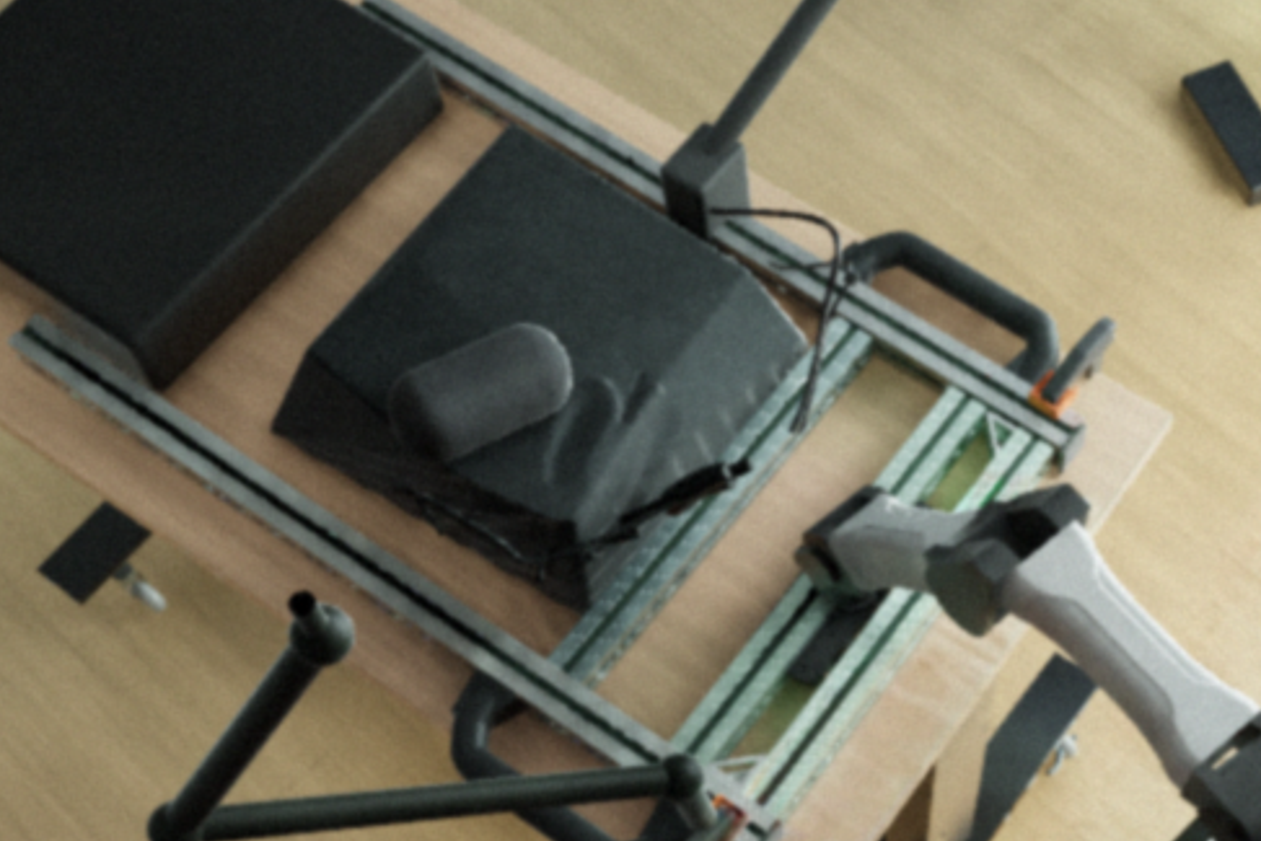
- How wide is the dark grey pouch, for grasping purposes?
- 0.07 m
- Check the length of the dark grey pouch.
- 0.14 m
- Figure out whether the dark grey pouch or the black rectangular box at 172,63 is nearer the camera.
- the dark grey pouch
